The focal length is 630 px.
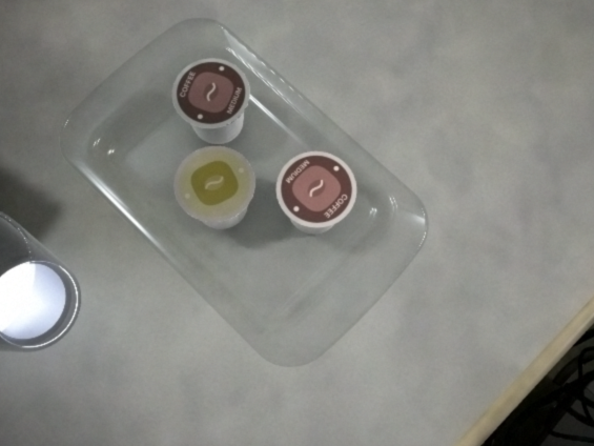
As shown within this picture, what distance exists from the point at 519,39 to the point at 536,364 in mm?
245

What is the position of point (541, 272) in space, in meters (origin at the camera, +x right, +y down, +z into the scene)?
(0.169, 0.034, 0.430)

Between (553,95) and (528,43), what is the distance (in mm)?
46

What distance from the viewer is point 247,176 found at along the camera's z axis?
1.295 feet

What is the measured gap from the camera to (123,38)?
474mm

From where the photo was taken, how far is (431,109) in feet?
1.517

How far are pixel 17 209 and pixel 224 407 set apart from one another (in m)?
0.197

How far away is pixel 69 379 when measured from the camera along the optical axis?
0.406 m

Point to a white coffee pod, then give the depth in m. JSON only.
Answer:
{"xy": [220, 195], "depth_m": 0.390}

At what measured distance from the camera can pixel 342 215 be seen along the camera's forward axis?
1.275ft

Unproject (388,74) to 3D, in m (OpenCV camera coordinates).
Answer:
(0.069, -0.112, 0.470)

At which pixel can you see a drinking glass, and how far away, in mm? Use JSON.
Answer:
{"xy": [1, 305], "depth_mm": 407}

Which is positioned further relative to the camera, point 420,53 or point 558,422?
point 558,422

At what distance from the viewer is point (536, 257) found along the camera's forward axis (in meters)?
0.433

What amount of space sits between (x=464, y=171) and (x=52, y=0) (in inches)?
13.26

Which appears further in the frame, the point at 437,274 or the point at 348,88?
the point at 348,88

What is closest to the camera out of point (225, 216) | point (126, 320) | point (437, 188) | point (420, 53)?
point (225, 216)

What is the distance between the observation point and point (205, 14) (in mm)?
481

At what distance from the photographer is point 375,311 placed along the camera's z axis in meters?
0.421
